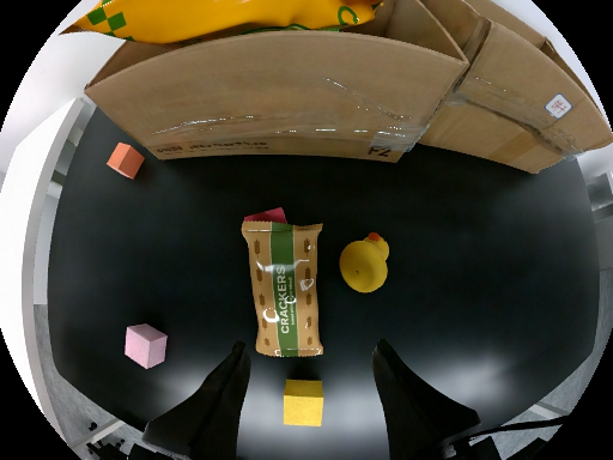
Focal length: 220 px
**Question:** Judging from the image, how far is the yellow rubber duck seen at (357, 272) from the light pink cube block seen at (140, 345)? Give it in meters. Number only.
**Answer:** 0.228

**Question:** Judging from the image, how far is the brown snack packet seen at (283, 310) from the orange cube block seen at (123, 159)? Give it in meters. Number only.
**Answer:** 0.269

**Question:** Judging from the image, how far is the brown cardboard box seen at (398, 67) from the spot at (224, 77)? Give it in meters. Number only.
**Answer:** 0.114

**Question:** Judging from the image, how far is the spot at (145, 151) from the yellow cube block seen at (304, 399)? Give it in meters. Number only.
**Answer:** 0.358

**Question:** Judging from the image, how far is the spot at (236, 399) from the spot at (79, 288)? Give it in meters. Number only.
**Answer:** 0.335

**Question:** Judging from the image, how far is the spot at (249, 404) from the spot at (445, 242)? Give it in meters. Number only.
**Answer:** 0.276

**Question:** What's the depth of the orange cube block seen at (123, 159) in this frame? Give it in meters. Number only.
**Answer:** 0.207

